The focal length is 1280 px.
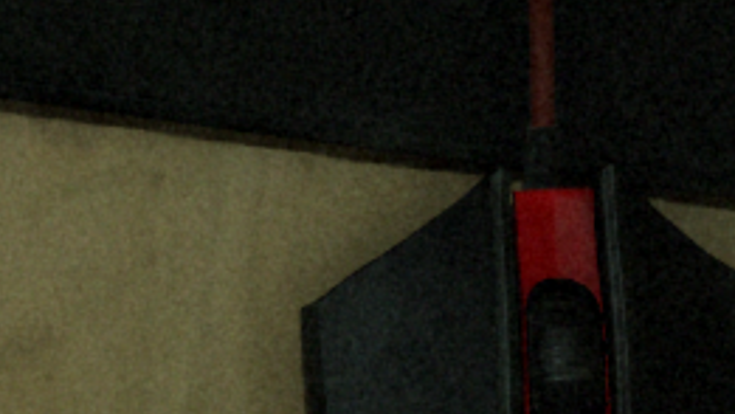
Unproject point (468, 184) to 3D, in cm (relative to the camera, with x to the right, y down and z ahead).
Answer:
(1.5, -0.3, 19.0)

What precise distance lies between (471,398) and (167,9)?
0.228 feet

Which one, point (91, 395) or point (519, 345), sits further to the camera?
point (91, 395)

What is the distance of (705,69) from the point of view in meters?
0.187

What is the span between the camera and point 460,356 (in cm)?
16.9

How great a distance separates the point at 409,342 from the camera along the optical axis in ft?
0.563

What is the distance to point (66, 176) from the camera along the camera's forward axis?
7.37 inches

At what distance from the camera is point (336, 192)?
0.189m

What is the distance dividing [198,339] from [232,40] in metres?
0.044

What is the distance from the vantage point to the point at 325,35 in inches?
7.24

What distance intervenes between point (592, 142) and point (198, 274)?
0.061 meters

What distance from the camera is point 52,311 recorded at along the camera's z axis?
7.44 inches

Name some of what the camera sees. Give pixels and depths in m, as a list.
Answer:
- black mouse [632,404]: 0.165 m

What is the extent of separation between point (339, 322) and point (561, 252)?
31 mm

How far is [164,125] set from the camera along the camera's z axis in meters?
0.187

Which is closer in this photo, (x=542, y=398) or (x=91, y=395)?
(x=542, y=398)

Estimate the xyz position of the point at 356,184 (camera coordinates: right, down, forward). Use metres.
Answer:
(-0.002, -0.003, 0.189)
